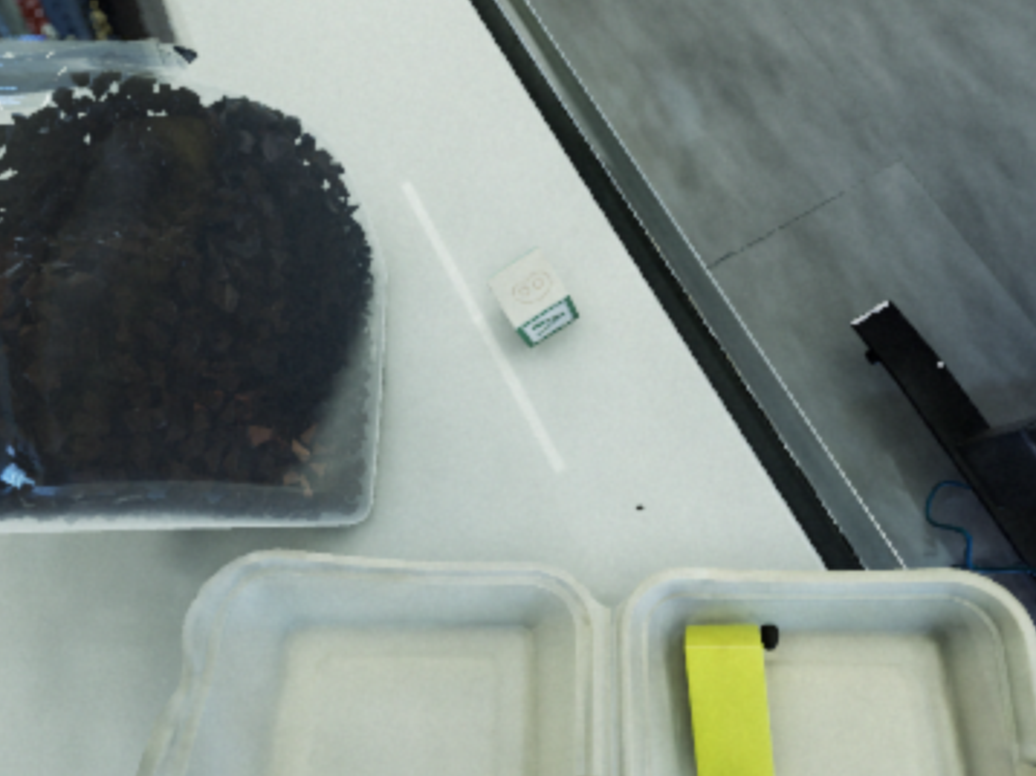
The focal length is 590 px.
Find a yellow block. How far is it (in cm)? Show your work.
Position in the image: (739, 716)
Edges: (691, 717), (769, 710)
Span in pixels = sqrt((769 - 691)^2 + (717 - 710)^2) = 78 px
True span: about 3.0 cm
Depth = focal length * true span / span in pixels = 590 * 3.0 / 78 = 22.7 cm
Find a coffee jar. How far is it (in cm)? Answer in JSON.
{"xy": [13, 285], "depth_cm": 13.3}
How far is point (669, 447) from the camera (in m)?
0.28
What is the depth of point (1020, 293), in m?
1.07
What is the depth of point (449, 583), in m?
0.24
